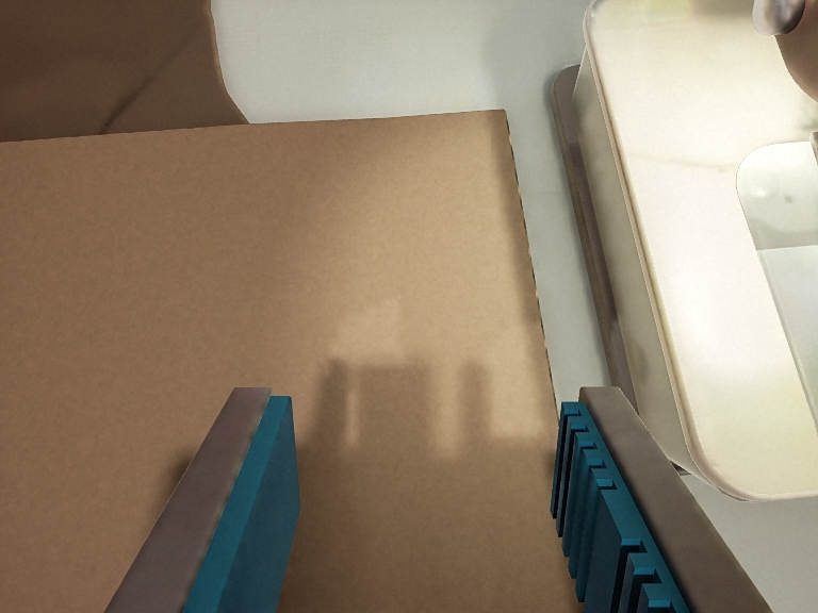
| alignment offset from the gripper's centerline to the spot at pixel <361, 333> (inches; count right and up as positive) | [-0.8, -1.8] |
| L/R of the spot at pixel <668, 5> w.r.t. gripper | right |
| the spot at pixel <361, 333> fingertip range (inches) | 6.0 |
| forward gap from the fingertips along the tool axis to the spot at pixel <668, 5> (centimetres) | 16.2 |
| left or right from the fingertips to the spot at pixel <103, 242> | left |
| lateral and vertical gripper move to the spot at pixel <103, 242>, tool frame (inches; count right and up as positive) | [-5.1, -0.6] |
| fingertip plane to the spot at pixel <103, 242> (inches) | 6.6 |
